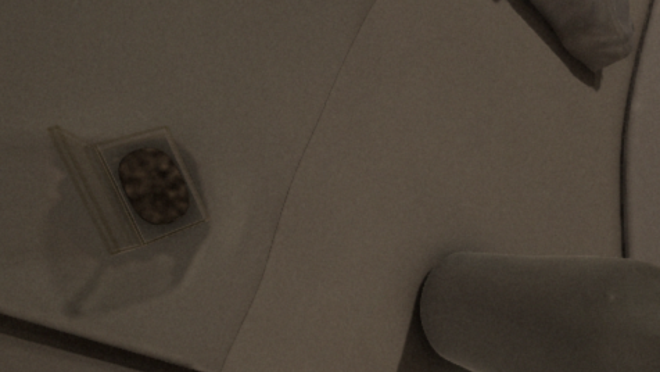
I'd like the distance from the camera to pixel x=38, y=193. Approximately 13.5 cm.
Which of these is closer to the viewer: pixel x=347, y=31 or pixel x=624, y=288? Pixel x=624, y=288.
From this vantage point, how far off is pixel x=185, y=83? Approximately 16.6 cm.
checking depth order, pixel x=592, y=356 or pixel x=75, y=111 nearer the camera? Pixel x=592, y=356.
